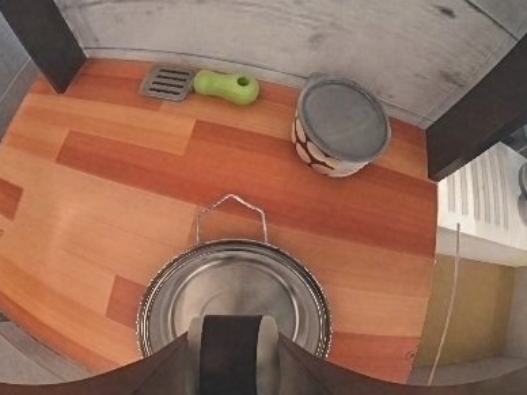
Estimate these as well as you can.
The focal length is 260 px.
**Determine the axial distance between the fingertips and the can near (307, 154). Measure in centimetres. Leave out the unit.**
8.9

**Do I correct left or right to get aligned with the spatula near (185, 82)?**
left

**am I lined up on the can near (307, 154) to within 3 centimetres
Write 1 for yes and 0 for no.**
0

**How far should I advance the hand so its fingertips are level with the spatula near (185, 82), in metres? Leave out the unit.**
0.139

